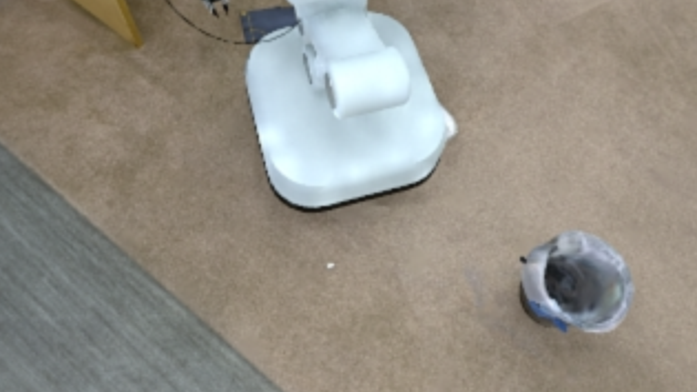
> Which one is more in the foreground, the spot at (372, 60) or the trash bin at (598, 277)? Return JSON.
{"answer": "spot at (372, 60)"}
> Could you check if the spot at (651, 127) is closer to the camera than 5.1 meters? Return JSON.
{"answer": true}
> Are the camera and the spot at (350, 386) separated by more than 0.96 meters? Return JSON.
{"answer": true}
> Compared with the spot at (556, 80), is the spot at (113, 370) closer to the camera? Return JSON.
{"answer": true}
